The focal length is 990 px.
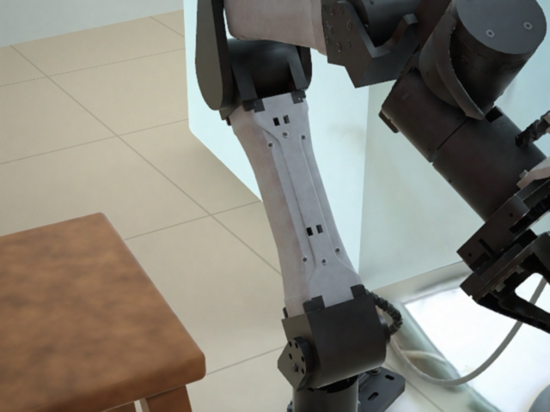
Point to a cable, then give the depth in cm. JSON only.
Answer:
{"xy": [504, 343], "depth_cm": 85.3}

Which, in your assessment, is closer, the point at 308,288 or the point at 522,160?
the point at 522,160

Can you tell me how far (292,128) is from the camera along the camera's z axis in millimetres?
884

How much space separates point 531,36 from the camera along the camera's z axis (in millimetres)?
567

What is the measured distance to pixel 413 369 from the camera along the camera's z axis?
101.5 centimetres

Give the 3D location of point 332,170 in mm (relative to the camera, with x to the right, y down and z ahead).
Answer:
(64, -40, 1097)

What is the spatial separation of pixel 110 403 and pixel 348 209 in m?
0.51

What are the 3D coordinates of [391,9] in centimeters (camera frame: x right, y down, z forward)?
(7.6, -13.0, 64.8)

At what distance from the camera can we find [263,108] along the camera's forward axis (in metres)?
0.88

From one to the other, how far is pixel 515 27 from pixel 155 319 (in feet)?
1.01

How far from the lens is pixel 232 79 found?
87.7cm

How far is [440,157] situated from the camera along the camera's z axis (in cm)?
63.2

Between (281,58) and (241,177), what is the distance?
469 mm

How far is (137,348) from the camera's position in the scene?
2.145 feet

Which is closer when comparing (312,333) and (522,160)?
(522,160)

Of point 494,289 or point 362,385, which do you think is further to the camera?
point 362,385

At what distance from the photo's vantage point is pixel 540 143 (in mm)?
1142

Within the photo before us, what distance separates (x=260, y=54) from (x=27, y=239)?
26.5cm
